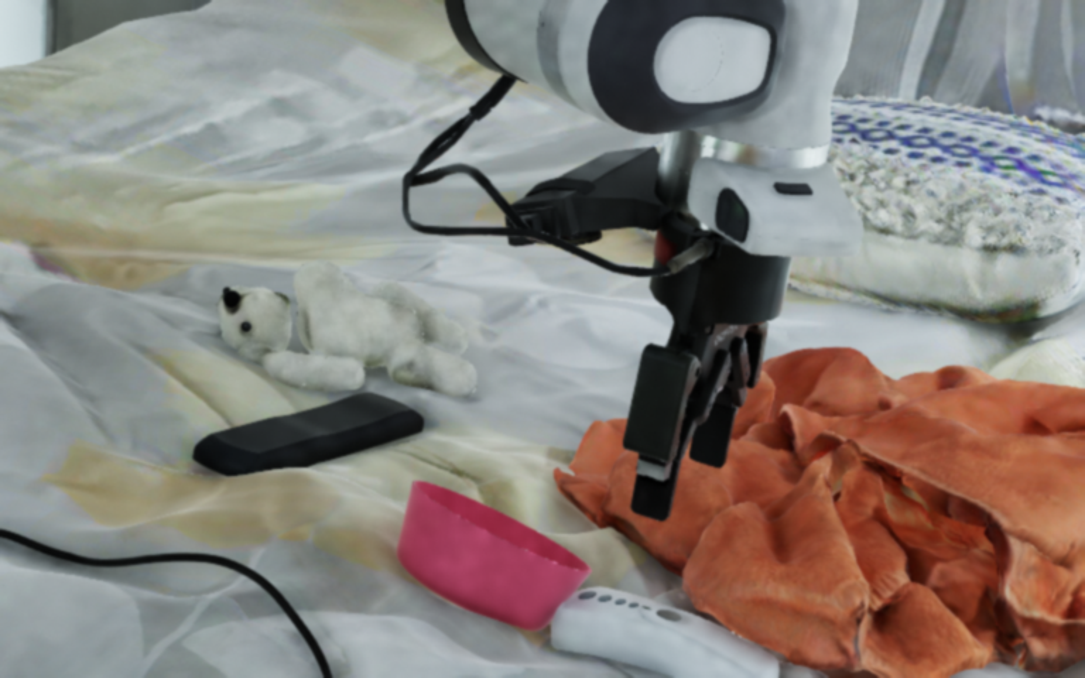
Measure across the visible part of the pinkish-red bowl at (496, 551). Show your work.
Actual size ≈ 10.5 cm
Edges: (402, 520), (564, 601)
Size in the image = √((564 - 402)² + (601 - 520)²) = 181 px
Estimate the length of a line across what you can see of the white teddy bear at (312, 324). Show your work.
Actual size ≈ 19.5 cm
Edges: (219, 320), (467, 332)
Size in the image = √((467 - 219)² + (332 - 320)²) = 248 px
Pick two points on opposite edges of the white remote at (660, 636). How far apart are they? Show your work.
Actual size ≈ 13.2 cm
Edges: (555, 611), (778, 665)
Size in the image = √((778 - 555)² + (665 - 611)²) = 229 px
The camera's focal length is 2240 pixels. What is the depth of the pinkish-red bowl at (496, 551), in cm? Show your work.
Distance from the camera = focal length · actual size / size in the image = 2240 · 10.5 / 181 = 129.9 cm
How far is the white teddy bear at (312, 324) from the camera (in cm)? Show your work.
Distance from the camera = focal length · actual size / size in the image = 2240 · 19.5 / 248 = 176.1 cm
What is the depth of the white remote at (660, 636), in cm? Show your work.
Distance from the camera = focal length · actual size / size in the image = 2240 · 13.2 / 229 = 129.1 cm
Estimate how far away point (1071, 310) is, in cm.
203.4
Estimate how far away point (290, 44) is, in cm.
261.4
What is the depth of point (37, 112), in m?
2.218
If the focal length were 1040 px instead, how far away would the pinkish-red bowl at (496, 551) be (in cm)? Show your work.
Distance from the camera = focal length · actual size / size in the image = 1040 · 10.5 / 181 = 60.3 cm
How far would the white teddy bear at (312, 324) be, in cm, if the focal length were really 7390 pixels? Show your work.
Distance from the camera = focal length · actual size / size in the image = 7390 · 19.5 / 248 = 581.1 cm
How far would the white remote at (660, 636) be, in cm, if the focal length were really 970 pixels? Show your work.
Distance from the camera = focal length · actual size / size in the image = 970 · 13.2 / 229 = 55.9 cm
